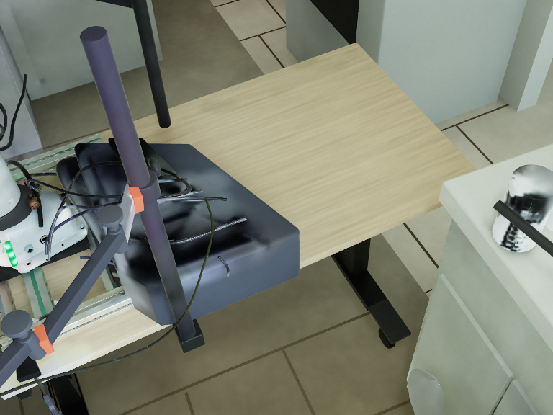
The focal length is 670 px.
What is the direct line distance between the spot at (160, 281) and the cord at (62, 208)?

0.24 m

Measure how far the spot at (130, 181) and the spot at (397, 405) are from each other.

1.37 m

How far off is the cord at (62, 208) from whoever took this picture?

1.29 m

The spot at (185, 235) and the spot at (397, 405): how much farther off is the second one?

0.71 m

